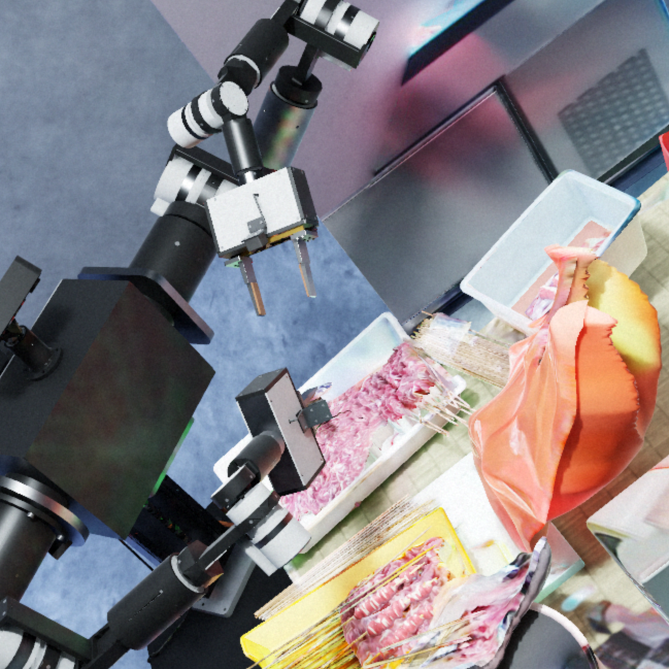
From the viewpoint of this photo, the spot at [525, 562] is 5.3 feet away.
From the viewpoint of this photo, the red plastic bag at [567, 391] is 5.0 feet away.
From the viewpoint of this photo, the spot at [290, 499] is 6.8 feet away.
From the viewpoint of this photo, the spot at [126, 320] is 6.7 feet away.
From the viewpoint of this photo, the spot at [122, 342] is 6.7 feet away.
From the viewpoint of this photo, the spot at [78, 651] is 5.1 feet away.
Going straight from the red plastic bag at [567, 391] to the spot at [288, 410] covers 1.2 feet.
